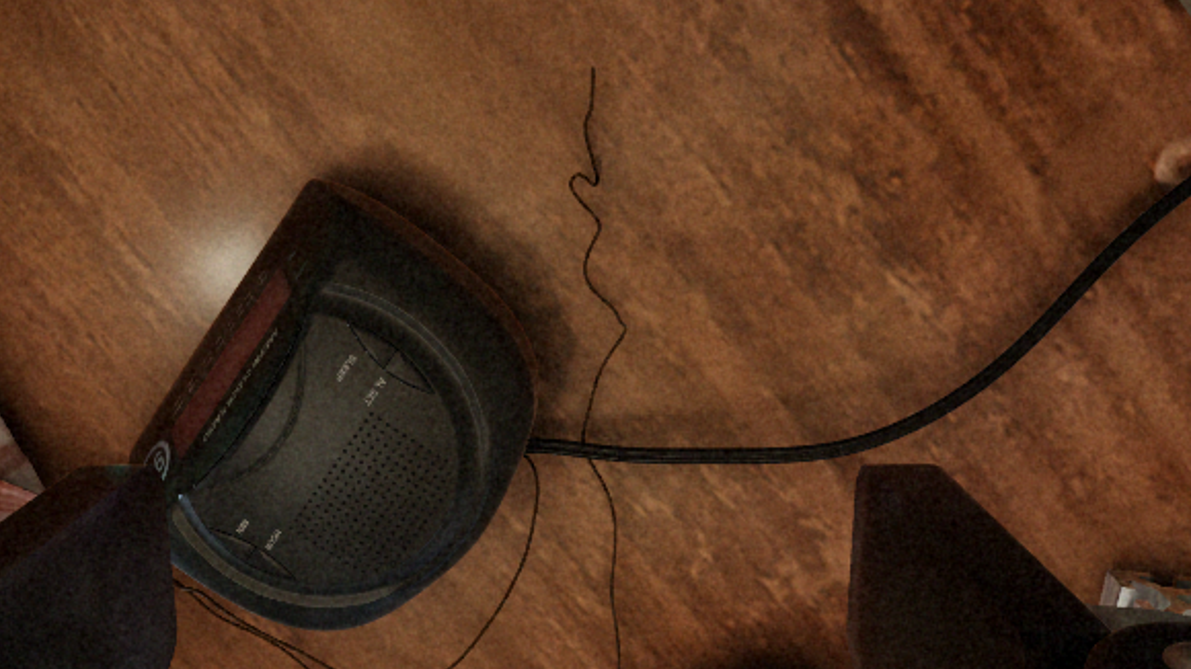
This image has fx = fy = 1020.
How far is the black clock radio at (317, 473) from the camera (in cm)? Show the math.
Physical size ≈ 13.1 cm
Endpoints: (232, 603), (458, 260)
Size in pixels = √((458 − 232)² + (603 − 260)²) = 411 px
Depth = focal length × physical size ÷ size in pixels = 1020 × 13.1 ÷ 411 = 32.5 cm
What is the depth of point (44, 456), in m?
0.365
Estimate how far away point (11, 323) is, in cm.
35.2
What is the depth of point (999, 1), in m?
0.311
